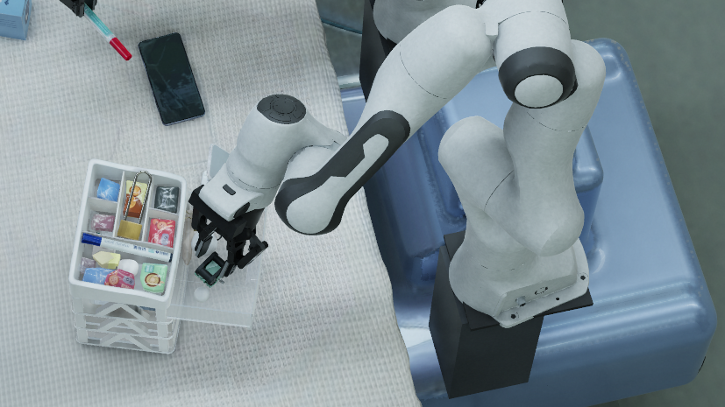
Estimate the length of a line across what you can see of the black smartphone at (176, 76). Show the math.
True size ≈ 7.4 cm
Edge pixels: (150, 85), (192, 72)
Size in the image = √((192 − 150)² + (85 − 72)²) = 44 px
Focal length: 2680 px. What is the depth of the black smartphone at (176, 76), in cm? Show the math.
Distance = focal length × true size ÷ size in the image = 2680 × 7.4 ÷ 44 = 450.7 cm
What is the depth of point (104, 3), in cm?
457.9
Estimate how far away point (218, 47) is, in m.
4.535
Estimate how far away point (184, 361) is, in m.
4.276
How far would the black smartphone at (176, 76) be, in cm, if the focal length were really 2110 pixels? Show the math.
Distance = focal length × true size ÷ size in the image = 2110 × 7.4 ÷ 44 = 354.9 cm
